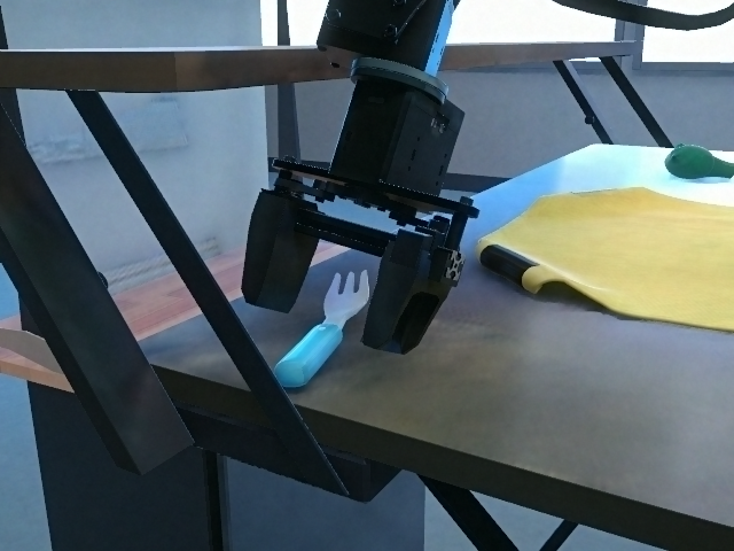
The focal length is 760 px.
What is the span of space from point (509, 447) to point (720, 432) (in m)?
0.08

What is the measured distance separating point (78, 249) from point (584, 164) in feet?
2.08

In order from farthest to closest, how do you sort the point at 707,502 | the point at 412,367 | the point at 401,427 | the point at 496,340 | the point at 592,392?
the point at 496,340, the point at 412,367, the point at 592,392, the point at 401,427, the point at 707,502

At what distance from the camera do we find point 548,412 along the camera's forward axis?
28.1 cm

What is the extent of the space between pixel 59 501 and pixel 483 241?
51.5cm

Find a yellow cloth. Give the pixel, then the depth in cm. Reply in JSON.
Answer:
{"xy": [609, 232], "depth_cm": 53.3}

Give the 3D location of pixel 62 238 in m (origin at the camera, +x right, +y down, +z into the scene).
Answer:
(-0.128, -0.016, 0.321)

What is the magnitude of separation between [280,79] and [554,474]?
19.8 cm

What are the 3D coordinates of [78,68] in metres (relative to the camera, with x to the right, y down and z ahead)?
(-0.113, -0.081, 0.298)

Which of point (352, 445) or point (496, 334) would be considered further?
point (496, 334)

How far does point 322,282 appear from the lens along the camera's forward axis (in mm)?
433

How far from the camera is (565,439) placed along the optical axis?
0.862 ft

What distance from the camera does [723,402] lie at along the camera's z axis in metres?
0.29

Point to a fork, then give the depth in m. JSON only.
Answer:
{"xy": [348, 303], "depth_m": 0.368}

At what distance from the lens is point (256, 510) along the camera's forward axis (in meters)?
0.67

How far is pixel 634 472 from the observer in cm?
24.2

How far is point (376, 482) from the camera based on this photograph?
286mm

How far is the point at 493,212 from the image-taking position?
0.60 meters

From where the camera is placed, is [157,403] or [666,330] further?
[666,330]
